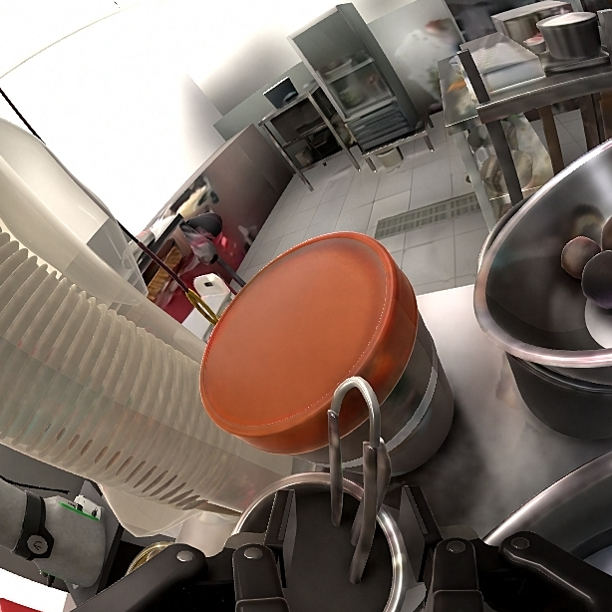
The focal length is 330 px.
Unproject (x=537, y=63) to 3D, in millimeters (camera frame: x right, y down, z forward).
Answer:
(495, -518, 448)

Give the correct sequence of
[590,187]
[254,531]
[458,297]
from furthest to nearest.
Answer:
[458,297]
[254,531]
[590,187]

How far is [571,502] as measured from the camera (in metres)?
0.098

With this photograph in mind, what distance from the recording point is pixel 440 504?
20.4 centimetres

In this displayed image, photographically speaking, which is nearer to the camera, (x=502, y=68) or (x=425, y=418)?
(x=425, y=418)

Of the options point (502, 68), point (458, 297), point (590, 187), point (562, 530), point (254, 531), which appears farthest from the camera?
point (502, 68)

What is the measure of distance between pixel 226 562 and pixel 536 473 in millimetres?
211

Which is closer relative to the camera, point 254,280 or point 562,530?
point 562,530

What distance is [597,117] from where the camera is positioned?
781 mm

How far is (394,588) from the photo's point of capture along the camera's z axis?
118 millimetres

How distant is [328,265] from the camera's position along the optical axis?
19.8 cm

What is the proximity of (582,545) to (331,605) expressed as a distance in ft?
0.498

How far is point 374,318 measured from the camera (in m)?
0.149

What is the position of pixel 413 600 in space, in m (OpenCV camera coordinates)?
(0.060, 0.184, 0.140)

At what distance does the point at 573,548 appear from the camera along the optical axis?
109 millimetres

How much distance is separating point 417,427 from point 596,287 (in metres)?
0.129

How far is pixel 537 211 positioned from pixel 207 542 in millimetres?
438

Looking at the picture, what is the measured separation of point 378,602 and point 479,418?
15.8 cm

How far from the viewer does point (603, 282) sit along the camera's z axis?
0.372 feet

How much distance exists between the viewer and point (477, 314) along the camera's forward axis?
0.136 metres

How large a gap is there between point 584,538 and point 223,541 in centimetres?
32.6

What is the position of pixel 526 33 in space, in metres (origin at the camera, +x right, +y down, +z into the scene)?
(0.629, -0.781, 0.565)

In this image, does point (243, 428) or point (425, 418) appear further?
point (425, 418)
